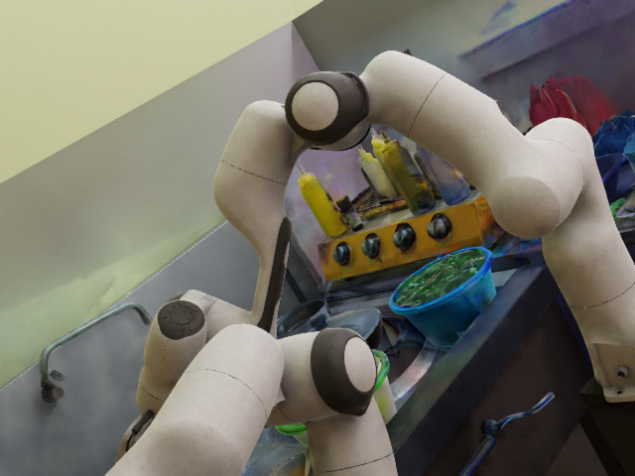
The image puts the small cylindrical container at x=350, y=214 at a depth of 2.06 m.
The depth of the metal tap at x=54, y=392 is 1.69 m.
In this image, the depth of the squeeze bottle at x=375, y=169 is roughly 2.08 m.
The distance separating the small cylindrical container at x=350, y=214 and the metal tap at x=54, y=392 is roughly 0.83 m.
